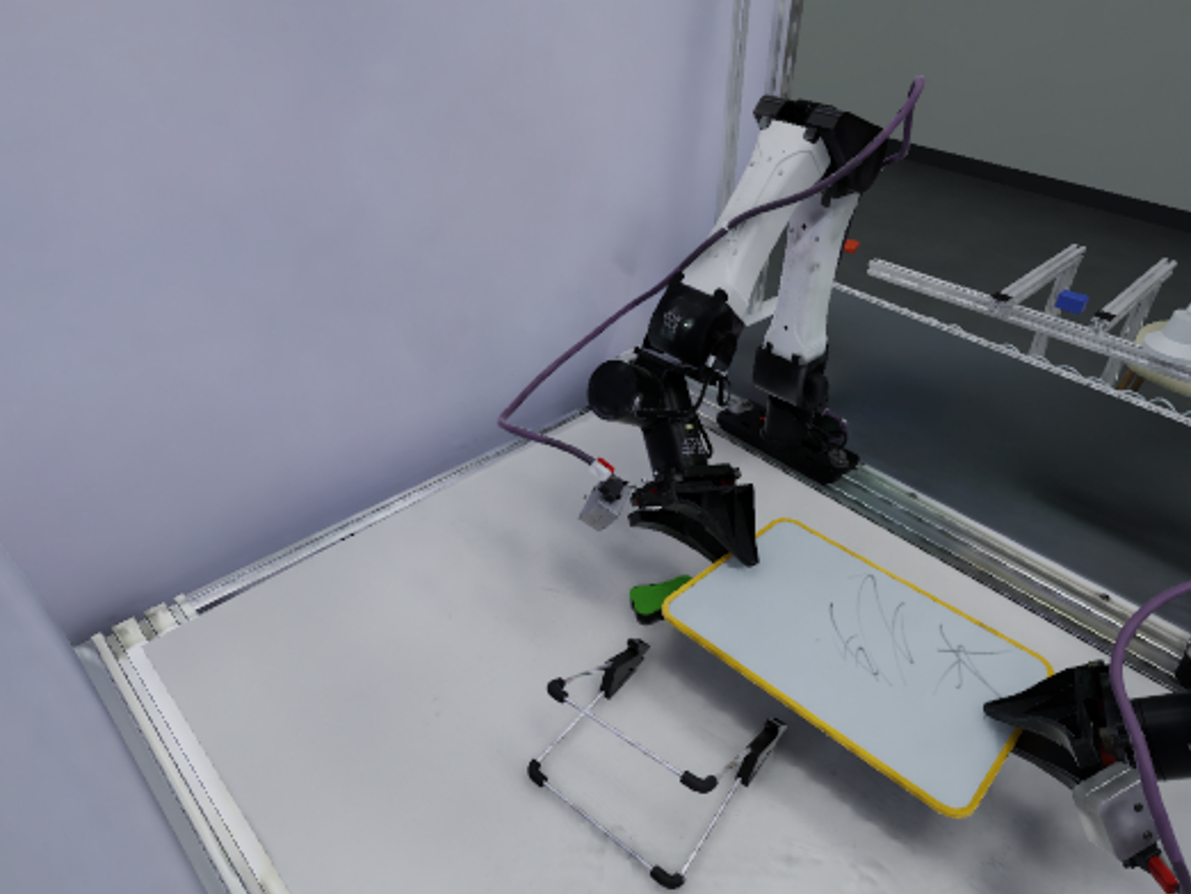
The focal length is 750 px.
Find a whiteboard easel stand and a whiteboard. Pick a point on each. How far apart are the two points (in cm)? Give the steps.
Whiteboard easel stand: at (619, 671), depth ≈ 69.8 cm
Whiteboard: at (911, 651), depth ≈ 67.4 cm
Offset in the image plane ≈ 26.4 cm
Depth offset = 69.8 − 67.4 = 2.4 cm
Distance = √(offset in the image plane² + depth offset²) = √(26.4² + 2.4²) = 26.5 cm
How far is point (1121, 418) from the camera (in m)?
1.12
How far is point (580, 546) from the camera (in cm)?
87.0
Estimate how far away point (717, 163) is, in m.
1.14
